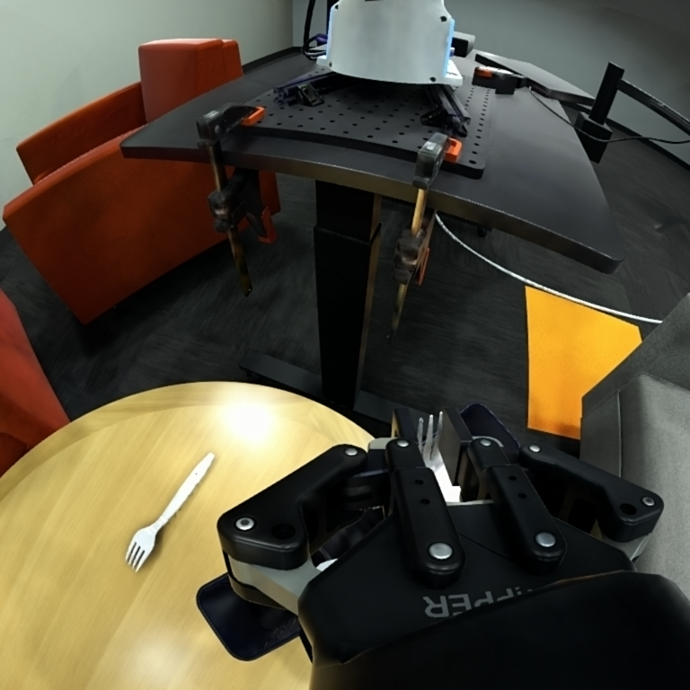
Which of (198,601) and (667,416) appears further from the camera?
(667,416)

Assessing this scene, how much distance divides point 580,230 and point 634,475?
553 mm

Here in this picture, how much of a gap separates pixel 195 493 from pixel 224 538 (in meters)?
0.294

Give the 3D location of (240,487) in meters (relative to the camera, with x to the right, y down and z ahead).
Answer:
(-0.106, 0.144, 0.327)

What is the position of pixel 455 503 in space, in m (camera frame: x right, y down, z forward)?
(0.032, 0.045, 0.091)

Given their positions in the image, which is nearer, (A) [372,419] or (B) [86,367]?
(A) [372,419]

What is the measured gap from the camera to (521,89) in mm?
564

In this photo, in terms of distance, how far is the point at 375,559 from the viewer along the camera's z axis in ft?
0.229

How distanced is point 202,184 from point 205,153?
2.176 ft

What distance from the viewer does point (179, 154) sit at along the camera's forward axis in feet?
1.083

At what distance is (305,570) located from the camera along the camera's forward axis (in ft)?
0.237

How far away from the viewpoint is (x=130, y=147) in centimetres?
33.9

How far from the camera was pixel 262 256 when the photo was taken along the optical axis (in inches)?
51.09

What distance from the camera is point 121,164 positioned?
66.4 cm

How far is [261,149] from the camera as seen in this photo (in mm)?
308

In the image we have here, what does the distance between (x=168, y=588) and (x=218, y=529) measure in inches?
12.00

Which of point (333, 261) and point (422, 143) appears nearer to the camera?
point (422, 143)
